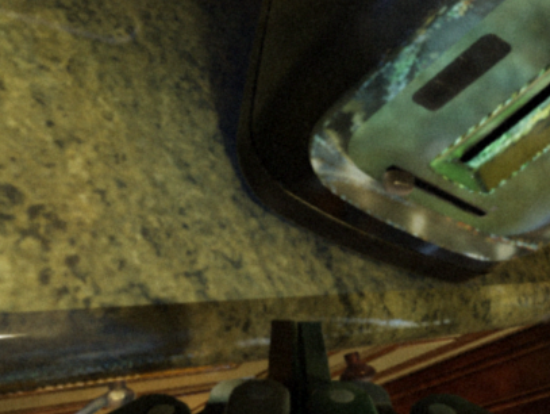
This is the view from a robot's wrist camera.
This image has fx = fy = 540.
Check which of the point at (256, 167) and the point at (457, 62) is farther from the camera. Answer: The point at (256, 167) is further.
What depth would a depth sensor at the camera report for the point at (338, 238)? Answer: Depth: 25.9 cm.
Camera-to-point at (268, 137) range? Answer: Approximately 23.6 cm.
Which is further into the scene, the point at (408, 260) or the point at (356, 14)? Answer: Farther: the point at (408, 260)
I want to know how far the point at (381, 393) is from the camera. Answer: It's 11.9 cm away.
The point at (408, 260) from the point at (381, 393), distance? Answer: Somewhere around 15.6 cm.
